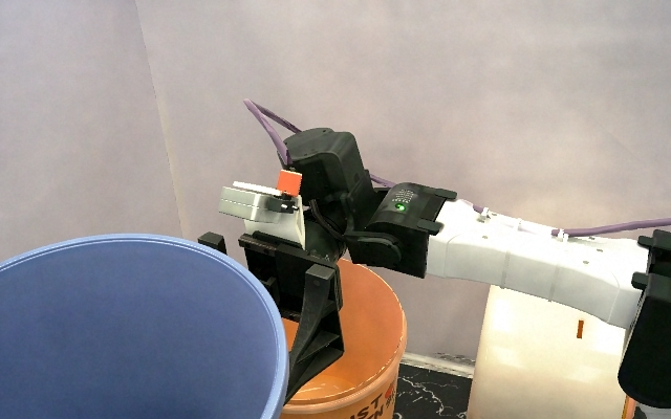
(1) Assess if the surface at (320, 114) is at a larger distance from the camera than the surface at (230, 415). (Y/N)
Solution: Y
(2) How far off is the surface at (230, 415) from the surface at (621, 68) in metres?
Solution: 0.547 m
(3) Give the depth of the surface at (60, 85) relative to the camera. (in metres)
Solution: 0.790 m
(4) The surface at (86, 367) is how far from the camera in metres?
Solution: 0.554 m
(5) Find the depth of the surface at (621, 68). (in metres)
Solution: 0.754 m
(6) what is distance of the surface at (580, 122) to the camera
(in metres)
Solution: 0.812 m
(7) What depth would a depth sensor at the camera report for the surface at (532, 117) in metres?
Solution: 0.822 m
